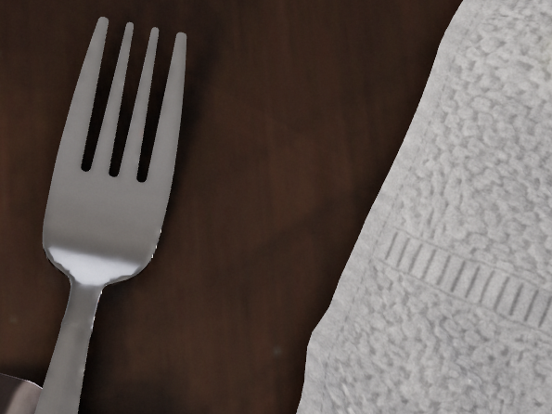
Need depth of the spot at x=512, y=339 from the camera.
513mm

Would the fork near x=80, y=230 be more than 350mm from the camera in this shot?
yes

From where this photo was taken, how far away is the spot at x=482, y=261?
519mm

Need depth of the spot at x=177, y=226 from the camera.
522mm

What's the distance from my viewpoint to the spot at x=321, y=331?
506mm

Can you tell how far the spot at x=178, y=345 is from the camera?
509mm

